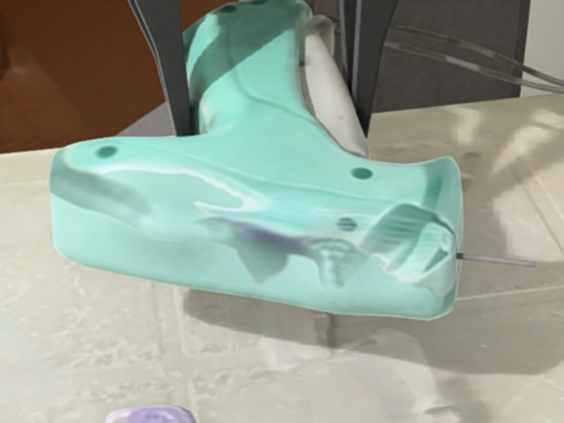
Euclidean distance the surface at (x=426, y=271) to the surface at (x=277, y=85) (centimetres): 9
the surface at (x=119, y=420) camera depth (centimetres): 40
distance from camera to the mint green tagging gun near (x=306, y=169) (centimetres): 42
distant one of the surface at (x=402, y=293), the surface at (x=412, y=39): surface at (x=412, y=39)
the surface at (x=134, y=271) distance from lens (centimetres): 42
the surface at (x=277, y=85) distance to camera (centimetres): 45
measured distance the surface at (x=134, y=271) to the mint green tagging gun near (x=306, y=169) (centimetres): 6
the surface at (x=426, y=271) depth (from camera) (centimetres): 40
